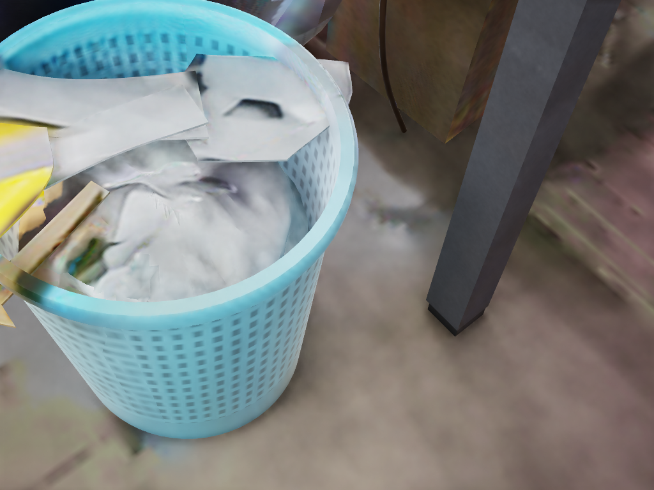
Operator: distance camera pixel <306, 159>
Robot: About 70.1 cm.
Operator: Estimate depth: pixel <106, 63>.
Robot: Estimated at 69.5 cm.
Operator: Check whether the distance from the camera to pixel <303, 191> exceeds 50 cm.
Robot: Yes
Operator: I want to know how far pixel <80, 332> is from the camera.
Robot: Approximately 58.1 cm.
